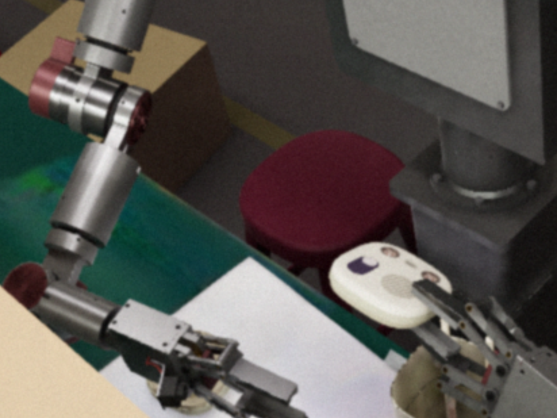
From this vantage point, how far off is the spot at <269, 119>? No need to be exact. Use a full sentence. In camera coordinates, the spot at <269, 119> has a depth of 2.9 m.
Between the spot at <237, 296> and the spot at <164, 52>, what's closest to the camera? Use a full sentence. Between the spot at <237, 296> and the spot at <164, 52>, the one more in the foreground is the spot at <237, 296>.
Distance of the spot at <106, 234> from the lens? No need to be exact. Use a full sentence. The scene depth at the spot at <106, 234> is 1.3 m.
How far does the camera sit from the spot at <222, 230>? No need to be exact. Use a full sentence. The image puts the spot at <222, 230> at a depth of 1.5 m.
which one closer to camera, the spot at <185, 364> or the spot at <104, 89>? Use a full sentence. Comparing the spot at <185, 364> with the spot at <104, 89>, the nearer to the camera is the spot at <185, 364>.
